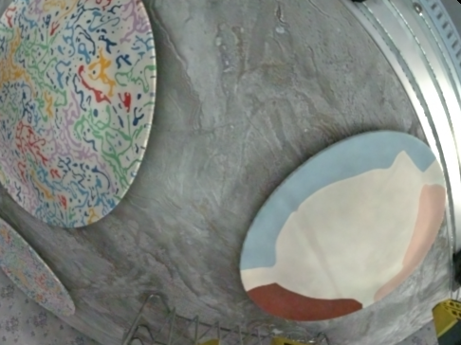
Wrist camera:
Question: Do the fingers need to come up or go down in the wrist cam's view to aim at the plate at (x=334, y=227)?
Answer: Up.

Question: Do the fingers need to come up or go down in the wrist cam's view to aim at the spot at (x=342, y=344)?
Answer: Down.

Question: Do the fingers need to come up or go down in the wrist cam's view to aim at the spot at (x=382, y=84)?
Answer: Up.

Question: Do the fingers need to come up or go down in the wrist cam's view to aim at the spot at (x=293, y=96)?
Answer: Up.

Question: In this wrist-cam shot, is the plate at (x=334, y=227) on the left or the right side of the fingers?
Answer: Right.

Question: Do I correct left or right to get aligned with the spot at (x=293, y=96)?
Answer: Right.

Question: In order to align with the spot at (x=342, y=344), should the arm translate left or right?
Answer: Right.

